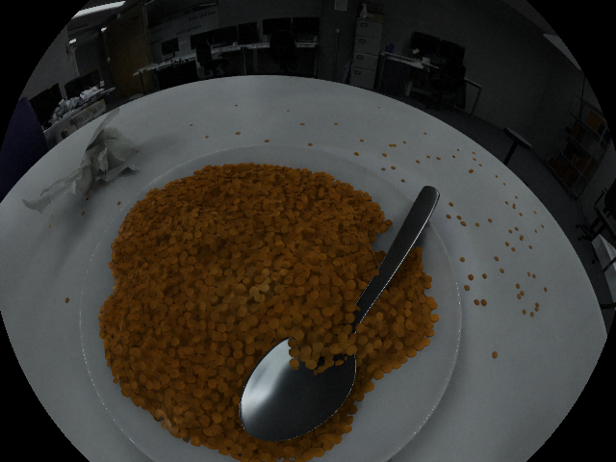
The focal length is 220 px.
- camera-to-teaspoon seen at (262, 406) distance: 0.052 metres
- farther item, the crumpled white trash seen at (109, 139) vs the white plate seen at (393, 197): the crumpled white trash
- point (189, 319) depth (from camera): 0.074 metres
- estimated depth of point (190, 367): 0.061 metres
